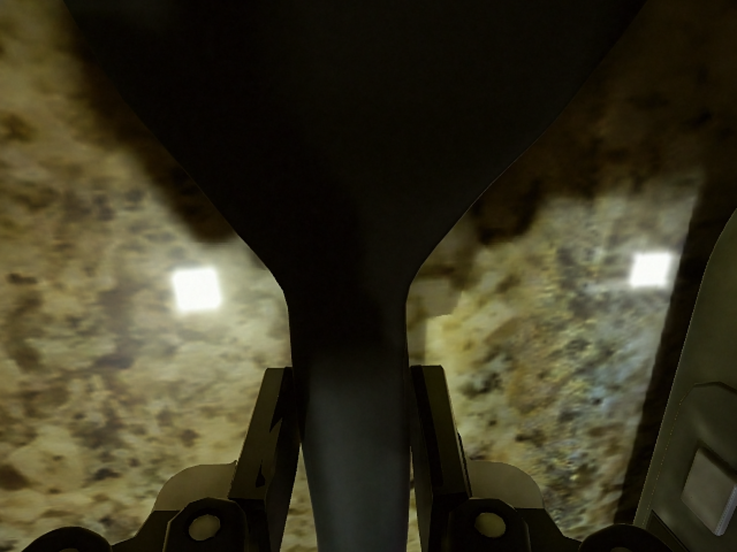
Prompt: Please determine how far apart the spot at (721, 2) and the spot at (304, 167) are. Report lengths in centimeters. Just the number.
Response: 9.1

Prompt: How far do you reckon the spot at (145, 225) is from the spot at (608, 485)? Report lengths in centimeters. Just the number.
Response: 17.2

Prompt: Has the spot at (486, 301) got more than 6 centimetres of space between it and the camera? Return a boolean.
Response: True

Prompt: I'd like to know the distance between the spot at (486, 301) and the spot at (437, 113). Report lengths in centimeters. Just the number.
Response: 6.4

Prompt: I want the one farther from the camera, the spot at (19, 323) or the spot at (304, 167).
Response: spot at (19, 323)

Prompt: How much distance separates the camera from the spot at (721, 2)? Report lengths in centimeters. Just the number.
Response: 11.1

Prompt: What is the depth value of the spot at (437, 113)? Report lengths in centimeters. Just the number.
Response: 9.4

Prompt: Give me the depth of the spot at (145, 225). Report lengths in centimeters. Just the number.
Response: 12.2

